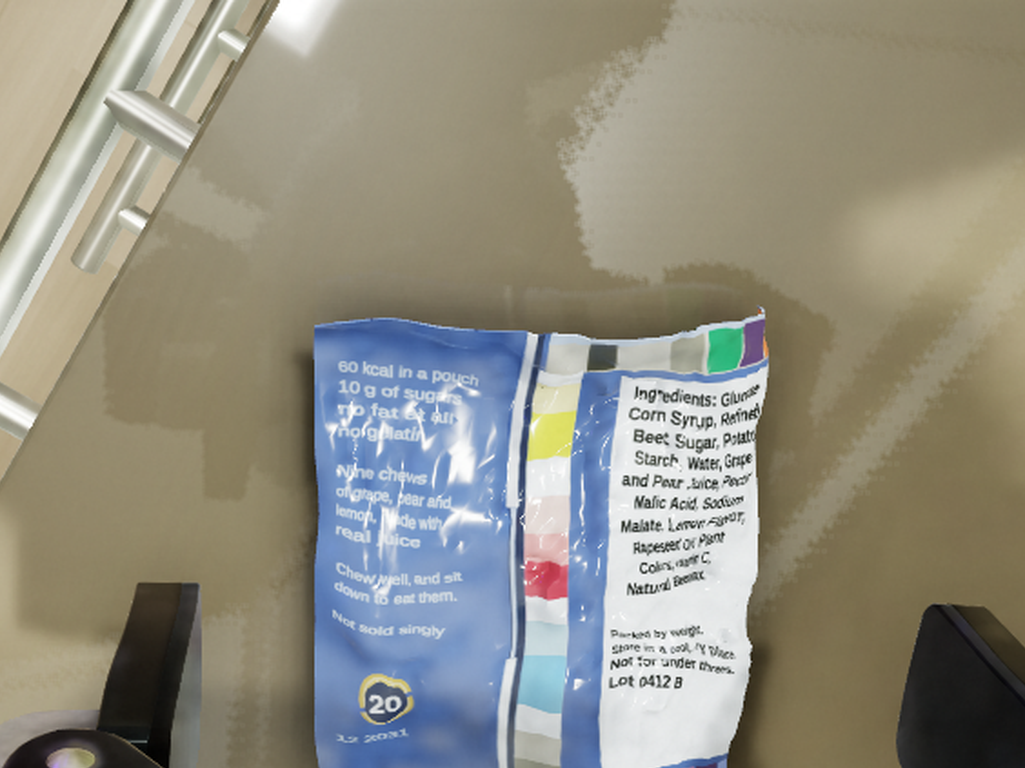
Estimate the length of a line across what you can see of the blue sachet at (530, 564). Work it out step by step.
Real size: about 6.4 cm
Edges: (314, 564), (757, 564)
Size in pixels = 757 - 314 = 443 px
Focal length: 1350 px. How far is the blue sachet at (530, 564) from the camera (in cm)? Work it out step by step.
Distance from the camera = focal length * real size / size in pixels = 1350 * 6.4 / 443 = 19.5 cm
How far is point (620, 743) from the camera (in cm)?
19.9
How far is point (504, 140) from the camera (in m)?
0.177
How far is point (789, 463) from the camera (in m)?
0.195
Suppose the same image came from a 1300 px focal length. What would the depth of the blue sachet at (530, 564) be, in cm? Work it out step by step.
Distance from the camera = focal length * real size / size in pixels = 1300 * 6.4 / 443 = 18.8 cm
